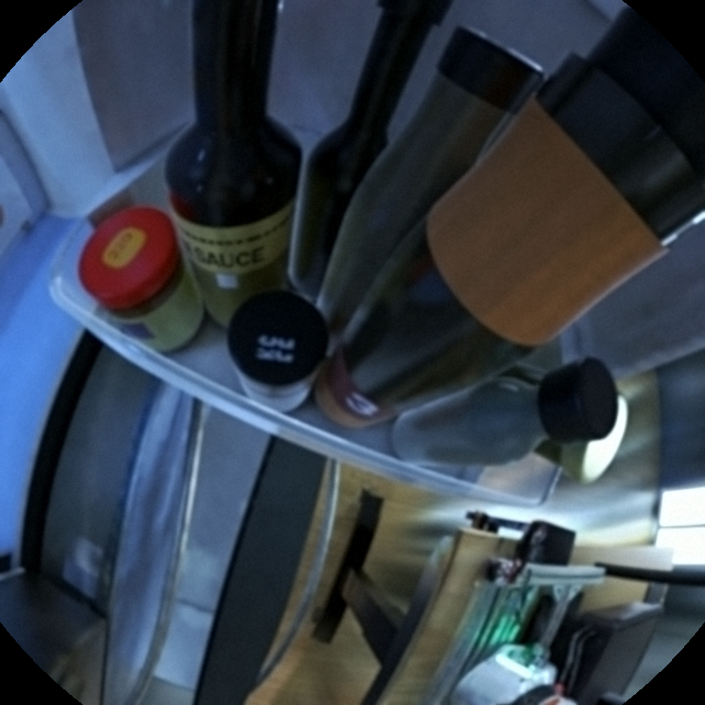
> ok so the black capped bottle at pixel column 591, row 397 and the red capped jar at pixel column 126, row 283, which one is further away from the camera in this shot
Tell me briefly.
The red capped jar is more distant.
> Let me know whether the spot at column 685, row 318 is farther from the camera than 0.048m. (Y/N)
Y
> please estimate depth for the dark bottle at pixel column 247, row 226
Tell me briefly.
Roughly 0.117m from the viewpoint.
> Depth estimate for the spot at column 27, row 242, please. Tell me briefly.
The depth is 0.226m.
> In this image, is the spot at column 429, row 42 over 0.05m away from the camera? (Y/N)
Y
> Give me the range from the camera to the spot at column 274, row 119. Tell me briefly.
It's 0.099m away.
